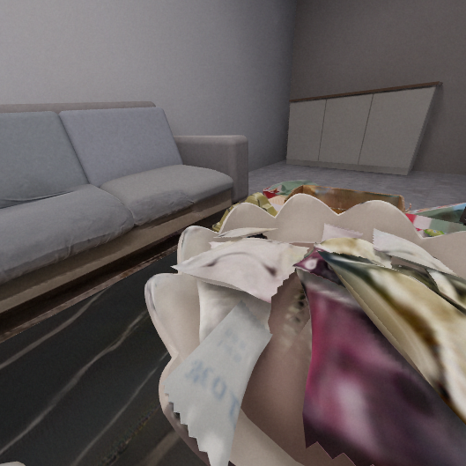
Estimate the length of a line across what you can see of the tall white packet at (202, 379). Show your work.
True span ≈ 2.4 cm
Edges: (174, 370), (244, 393)
Span in pixels = √((244 − 174)² + (393 − 370)²) = 74 px
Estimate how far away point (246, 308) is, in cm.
11.5
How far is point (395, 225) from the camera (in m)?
0.167
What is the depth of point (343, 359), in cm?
7.3
